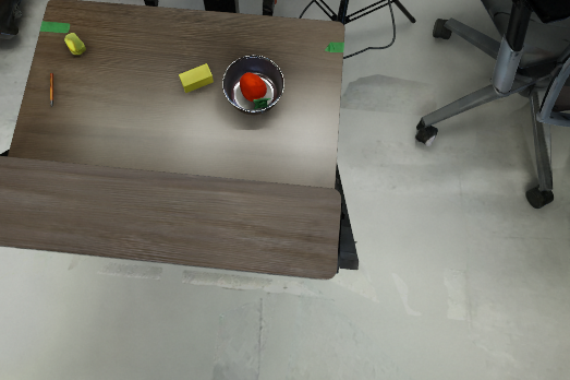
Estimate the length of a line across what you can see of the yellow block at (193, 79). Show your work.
Real size ≈ 6.1 cm
Edge pixels: (182, 84), (211, 72)
Size in pixels = √((211 − 182)² + (84 − 72)²) = 31 px
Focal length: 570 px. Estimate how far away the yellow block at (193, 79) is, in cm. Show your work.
Distance from the camera = focal length × real size ÷ size in pixels = 570 × 6.1 ÷ 31 = 112.2 cm
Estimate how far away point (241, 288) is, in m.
1.709
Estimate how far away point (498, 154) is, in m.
1.833
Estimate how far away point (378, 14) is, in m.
1.998
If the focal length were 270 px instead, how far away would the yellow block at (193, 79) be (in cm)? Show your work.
Distance from the camera = focal length × real size ÷ size in pixels = 270 × 6.1 ÷ 31 = 53.1 cm
